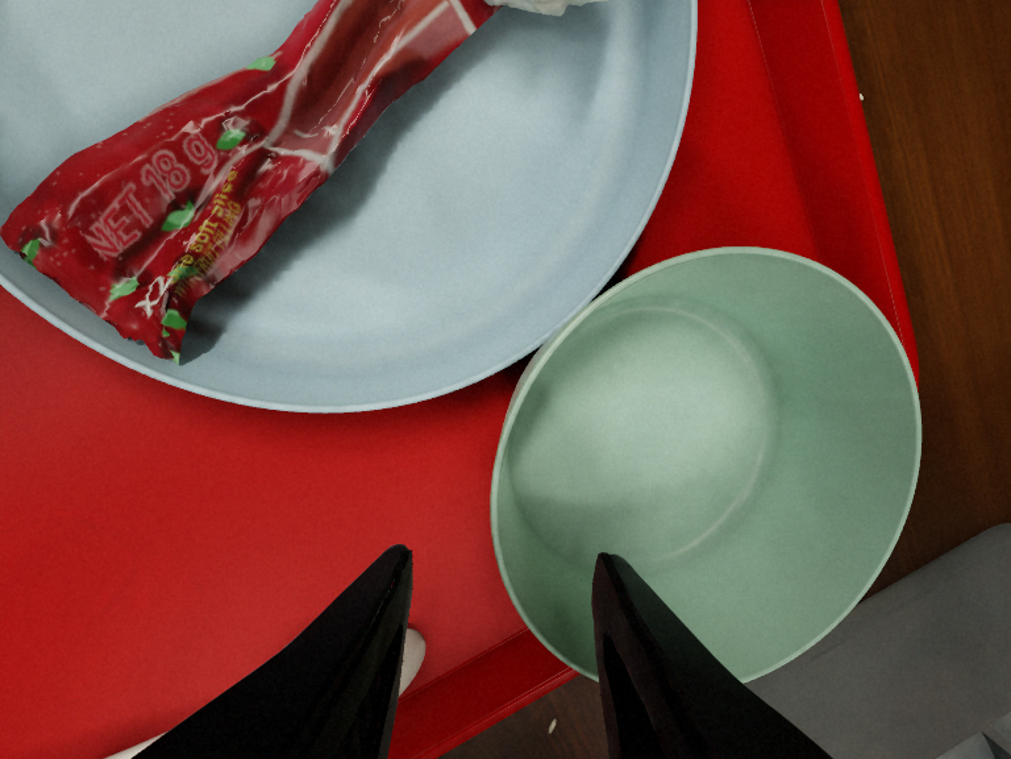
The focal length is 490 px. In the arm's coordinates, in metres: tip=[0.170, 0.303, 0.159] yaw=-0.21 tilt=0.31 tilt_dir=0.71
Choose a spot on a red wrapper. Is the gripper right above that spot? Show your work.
Red wrapper: pixel (182, 199)
Spot straight below the gripper: (464, 454)
Error right in the image ≈ -0.071 m
Error up in the image ≈ 0.072 m
Image right, in the arm's axes = (cos(yaw), sin(yaw)) = (cos(-0.21), sin(-0.21)) = (0.978, -0.208)
Image up, in the arm's axes = (-sin(yaw), cos(yaw)) = (0.208, 0.978)
Move = error right · image right + error up · image up = -0.071 · (0.978, -0.208) + 0.072 · (0.208, 0.978) = (-0.054, 0.085) m
Goal = tip + move = (0.170, 0.303) + (-0.054, 0.085) = (0.116, 0.388) m
Distance to move = √((-0.054)² + 0.085²) = 0.101 m
Lined up (within 0.02 m)? 0.101 ≥ 0.02, so no
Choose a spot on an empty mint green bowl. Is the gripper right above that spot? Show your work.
Empty mint green bowl: pixel (624, 447)
Spot straight below the gripper: (464, 454)
Error right in the image ≈ 0.055 m
Error up in the image ≈ 0.002 m
Image right, in the arm's axes = (cos(yaw), sin(yaw)) = (cos(-0.21), sin(-0.21)) = (0.978, -0.208)
Image up, in the arm's axes = (-sin(yaw), cos(yaw)) = (0.208, 0.978)
Move = error right · image right + error up · image up = 0.055 · (0.978, -0.208) + 0.002 · (0.208, 0.978) = (0.054, -0.009) m
Goal = tip + move = (0.170, 0.303) + (0.054, -0.009) = (0.224, 0.294) m
Distance to move = √(0.054² + (-0.009)²) = 0.055 m
Lined up (within 0.02 m)? 0.055 ≥ 0.02, so no
